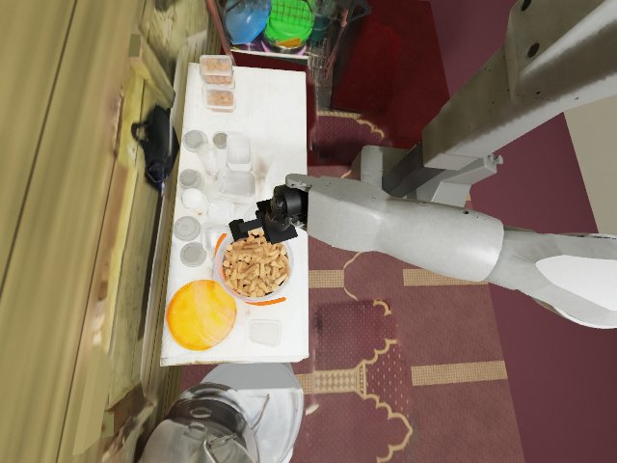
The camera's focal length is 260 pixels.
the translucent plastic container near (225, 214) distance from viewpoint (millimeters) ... 809
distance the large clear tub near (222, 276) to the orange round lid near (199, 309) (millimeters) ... 193
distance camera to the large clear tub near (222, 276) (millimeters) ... 681
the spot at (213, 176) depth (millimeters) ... 826
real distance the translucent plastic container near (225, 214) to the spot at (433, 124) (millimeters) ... 830
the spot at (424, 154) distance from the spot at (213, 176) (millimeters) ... 799
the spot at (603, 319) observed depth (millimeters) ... 304
